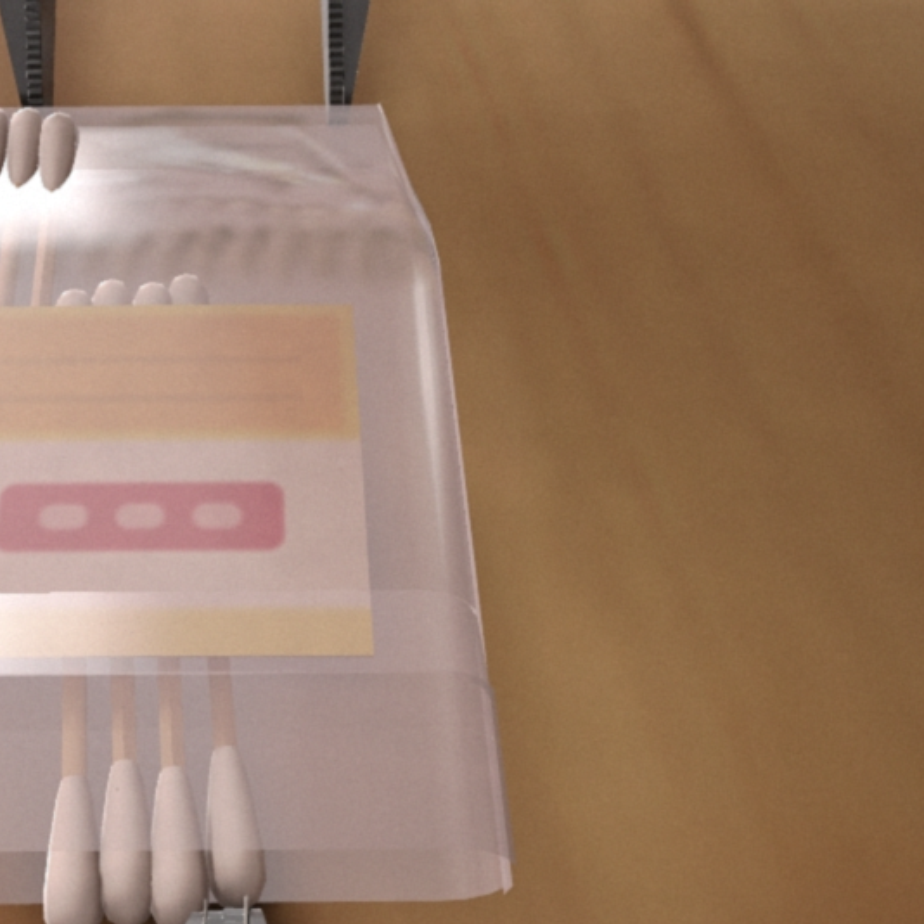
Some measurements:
Must the end effector translate rightward to align with the clear bag at column 54, row 613?
A. Yes
B. No
B
From the fingertips, how far forward (along the gripper axis) is the clear bag at column 54, row 613? Roughly is fine.
2cm
